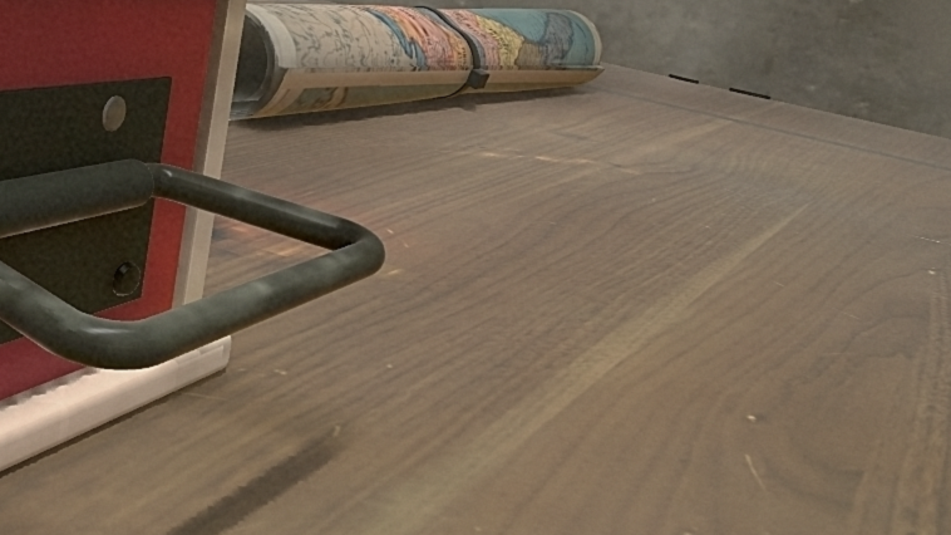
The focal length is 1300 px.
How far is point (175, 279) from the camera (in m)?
0.324
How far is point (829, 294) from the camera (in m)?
0.535
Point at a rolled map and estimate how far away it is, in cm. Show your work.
Location: (512, 49)
Opposite edges: (408, 7), (417, 100)
Size in pixels = √((417 − 408)² + (100 − 7)²) = 93 px
True size ≈ 5.8 cm
Depth = focal length × true size / size in pixels = 1300 × 5.8 / 93 = 81.1 cm
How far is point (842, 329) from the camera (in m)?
0.486
